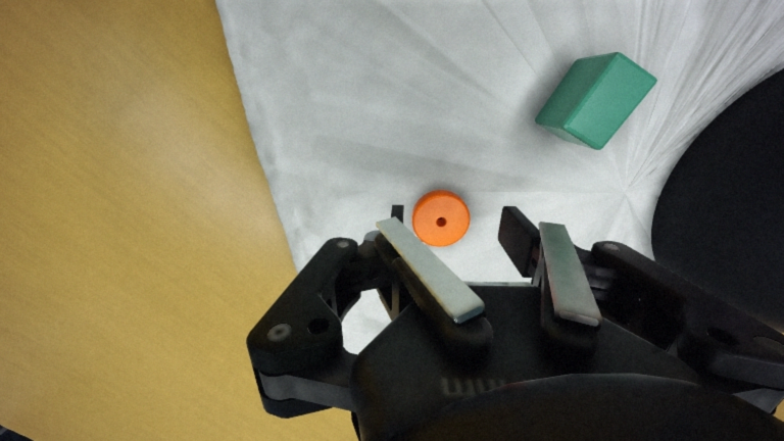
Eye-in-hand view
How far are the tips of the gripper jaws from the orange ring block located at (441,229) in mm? 14 mm
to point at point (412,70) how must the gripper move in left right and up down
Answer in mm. left by 24 mm, then up by 78 mm
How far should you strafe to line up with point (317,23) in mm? left by 74 mm
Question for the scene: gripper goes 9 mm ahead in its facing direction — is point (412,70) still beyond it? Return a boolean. true
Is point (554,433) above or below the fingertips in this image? below
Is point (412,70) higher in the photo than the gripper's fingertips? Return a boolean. true
